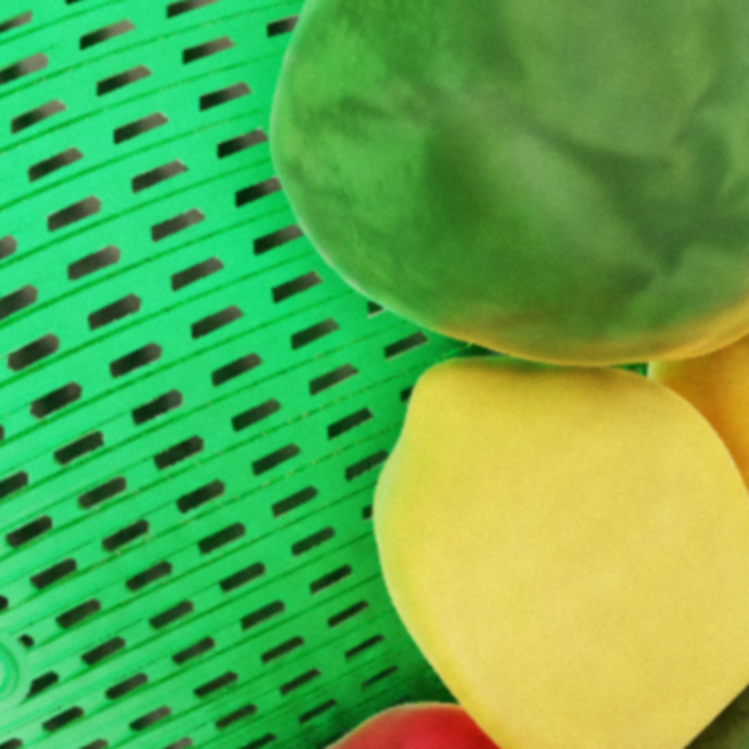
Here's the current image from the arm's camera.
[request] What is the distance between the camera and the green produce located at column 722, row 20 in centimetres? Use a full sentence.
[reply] From the lens, the green produce located at column 722, row 20 is about 5 cm away.
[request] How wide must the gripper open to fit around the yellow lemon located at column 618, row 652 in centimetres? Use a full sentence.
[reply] The span of the yellow lemon located at column 618, row 652 from edge to edge is 4 cm.
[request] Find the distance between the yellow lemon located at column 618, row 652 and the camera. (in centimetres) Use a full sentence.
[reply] The yellow lemon located at column 618, row 652 sits 8 cm from the camera.
